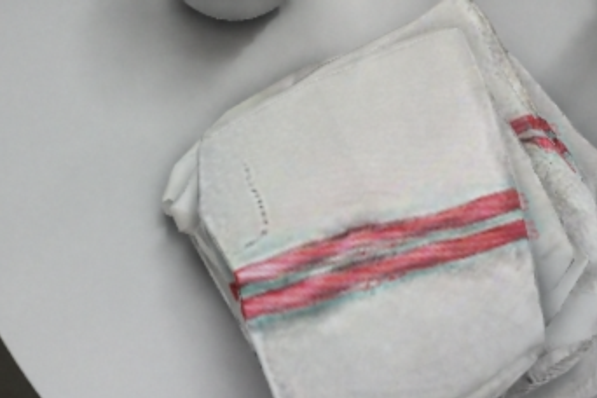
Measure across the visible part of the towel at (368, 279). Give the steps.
Physical span ≈ 16.1 cm
Endpoints: (248, 329), (555, 202)
Apparent span = sqrt((555 - 248)^2 + (329 - 202)^2) = 332 px
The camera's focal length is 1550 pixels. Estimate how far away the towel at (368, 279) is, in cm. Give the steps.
Depth = focal length * physical span / apparent span = 1550 * 16.1 / 332 = 75.2 cm
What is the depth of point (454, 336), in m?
0.740
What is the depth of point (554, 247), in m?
0.742
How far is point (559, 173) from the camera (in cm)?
76.8
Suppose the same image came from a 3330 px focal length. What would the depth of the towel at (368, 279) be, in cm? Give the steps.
Depth = focal length * physical span / apparent span = 3330 * 16.1 / 332 = 161.5 cm
